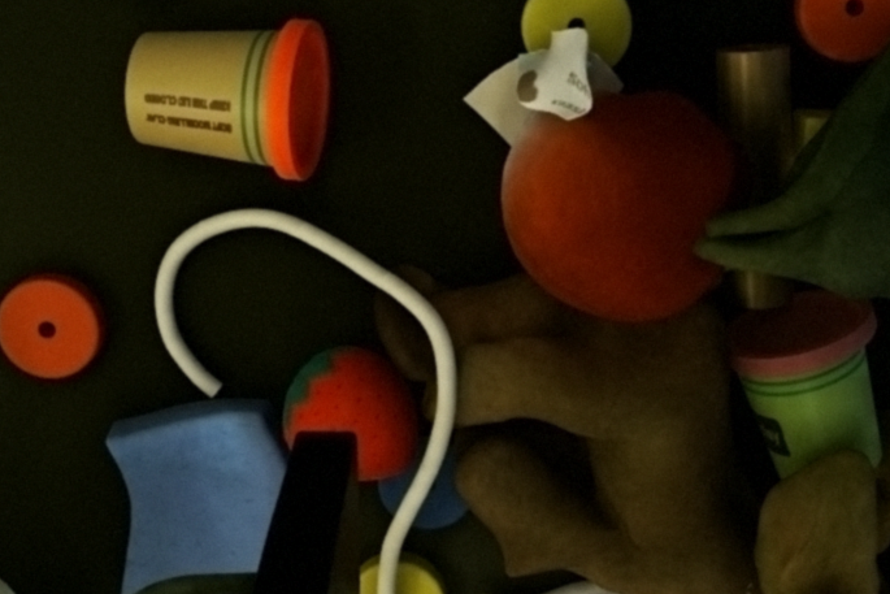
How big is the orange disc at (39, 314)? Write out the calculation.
Physical span ~ 3.7 cm
Endpoints: (13, 288), (88, 363)
Span in pixels = sqrt((88 - 13)**2 + (363 - 288)**2) = 106 px
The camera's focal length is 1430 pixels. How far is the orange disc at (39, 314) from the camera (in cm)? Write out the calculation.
Distance from the camera = focal length * physical span / span in pixels = 1430 * 3.7 / 106 = 49.9 cm
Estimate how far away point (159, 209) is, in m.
0.506
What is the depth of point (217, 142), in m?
0.460
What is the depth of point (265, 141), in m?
0.454
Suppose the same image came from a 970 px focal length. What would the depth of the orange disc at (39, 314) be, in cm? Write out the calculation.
Distance from the camera = focal length * physical span / span in pixels = 970 * 3.7 / 106 = 33.9 cm
